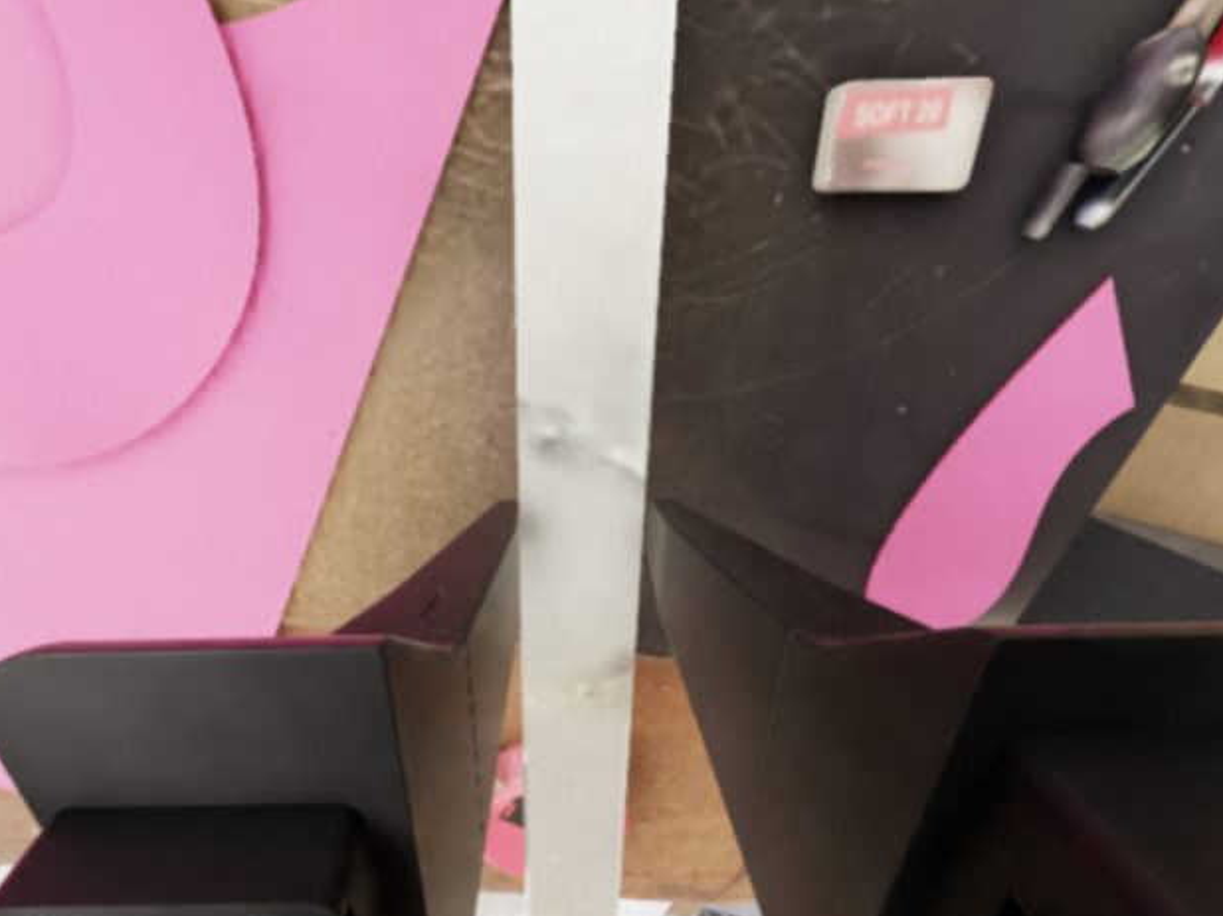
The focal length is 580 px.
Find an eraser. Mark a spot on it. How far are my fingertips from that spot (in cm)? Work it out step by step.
Where the fingertips would meet: at (576, 525), depth ≈ 11.4 cm
Eraser: at (873, 155), depth ≈ 12.5 cm
Forward = object depth - fingertip depth = 12.5 - 11.4 = 1.1 cm
Right of the fingertips ≈ 6.5 cm
Down from the fingertips ≈ -7.8 cm
Distance = √(forward² + right² + down²) = √(1.1² + 6.5² + (-7.8)²) = 10.2 cm
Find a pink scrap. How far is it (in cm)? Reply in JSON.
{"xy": [939, 541], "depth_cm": 17.4}
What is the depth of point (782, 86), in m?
0.126
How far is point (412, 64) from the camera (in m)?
0.121
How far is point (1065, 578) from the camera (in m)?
0.265
